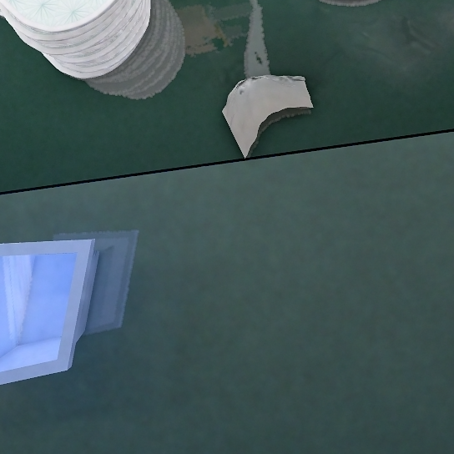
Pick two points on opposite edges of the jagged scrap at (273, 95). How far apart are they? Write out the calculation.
Actual span: about 12.2 cm
Endpoints: (230, 128), (300, 75)
Span in pixels = sqrt((300 - 230)^2 + (128 - 75)^2) = 88 px
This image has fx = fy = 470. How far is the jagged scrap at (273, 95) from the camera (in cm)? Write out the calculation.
Distance from the camera = focal length * actual span / span in pixels = 470 * 12.2 / 88 = 65.2 cm
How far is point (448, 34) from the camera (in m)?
0.645
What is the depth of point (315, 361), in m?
0.620
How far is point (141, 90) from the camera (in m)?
0.668
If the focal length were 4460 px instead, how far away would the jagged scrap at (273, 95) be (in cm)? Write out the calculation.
Distance from the camera = focal length * actual span / span in pixels = 4460 * 12.2 / 88 = 618.3 cm
